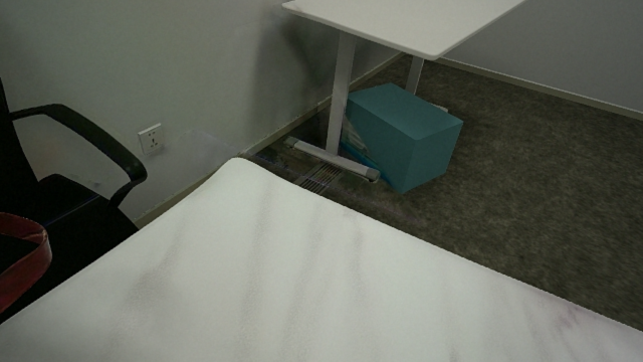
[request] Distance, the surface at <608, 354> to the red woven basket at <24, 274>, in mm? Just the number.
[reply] 528
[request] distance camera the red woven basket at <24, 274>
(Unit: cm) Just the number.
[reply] 23.7
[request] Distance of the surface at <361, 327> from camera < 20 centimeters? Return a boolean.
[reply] false
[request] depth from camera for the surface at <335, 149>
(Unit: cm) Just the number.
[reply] 182.8
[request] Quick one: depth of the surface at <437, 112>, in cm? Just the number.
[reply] 177.4
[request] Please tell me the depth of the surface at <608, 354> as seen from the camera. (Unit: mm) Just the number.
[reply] 395
